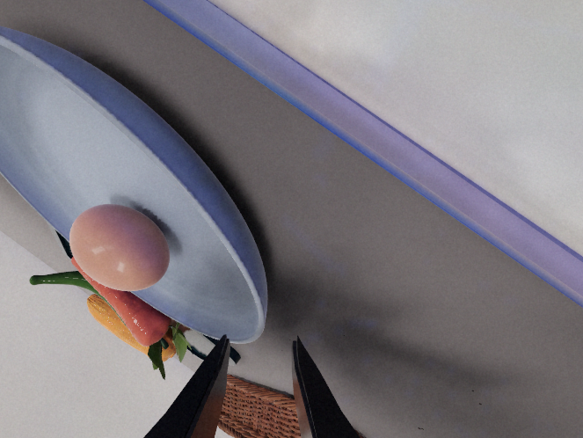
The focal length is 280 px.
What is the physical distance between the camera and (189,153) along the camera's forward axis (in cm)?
9.1

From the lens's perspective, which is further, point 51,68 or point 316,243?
point 316,243

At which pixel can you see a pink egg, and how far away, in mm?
(114, 261), 133 mm

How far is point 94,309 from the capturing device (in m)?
0.35

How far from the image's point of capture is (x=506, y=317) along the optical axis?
0.10 metres

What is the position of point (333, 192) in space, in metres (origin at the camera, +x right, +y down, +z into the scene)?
(0.014, -0.009, 0.094)

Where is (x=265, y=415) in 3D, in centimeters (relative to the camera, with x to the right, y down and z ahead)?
(-3.3, 24.8, 34.4)

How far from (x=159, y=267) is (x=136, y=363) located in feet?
2.21

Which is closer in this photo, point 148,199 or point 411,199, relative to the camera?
point 411,199

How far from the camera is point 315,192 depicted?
0.319ft

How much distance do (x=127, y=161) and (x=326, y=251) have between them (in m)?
0.11

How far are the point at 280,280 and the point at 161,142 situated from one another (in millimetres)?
96

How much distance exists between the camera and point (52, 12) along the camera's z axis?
0.10m

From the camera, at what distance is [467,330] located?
109mm

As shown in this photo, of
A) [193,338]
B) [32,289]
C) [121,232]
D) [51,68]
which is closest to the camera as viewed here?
[51,68]

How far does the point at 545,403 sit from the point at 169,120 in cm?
18.9

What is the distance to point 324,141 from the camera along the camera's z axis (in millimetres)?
82

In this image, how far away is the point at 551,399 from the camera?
113 millimetres
